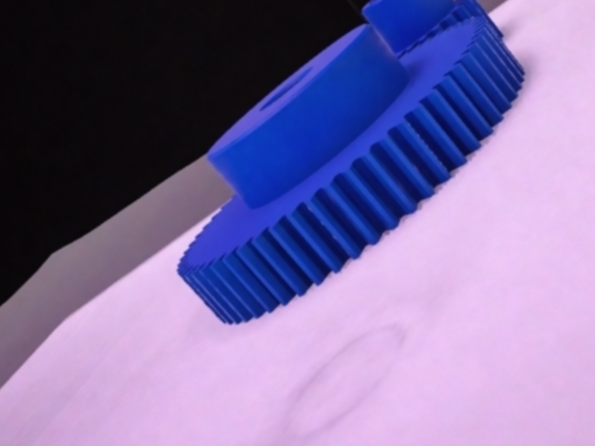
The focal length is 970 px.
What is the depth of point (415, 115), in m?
0.128
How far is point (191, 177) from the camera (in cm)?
43.2
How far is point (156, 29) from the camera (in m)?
0.929
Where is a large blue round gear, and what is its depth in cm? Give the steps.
Position in the image: (299, 169)
Edges: (185, 283), (492, 28)
Size in the image = √((492 - 185)² + (283 - 28)²) = 399 px
Real size ≈ 5.7 cm
Distance from the camera = focal length × real size / size in the image = 970 × 5.7 / 399 = 13.9 cm
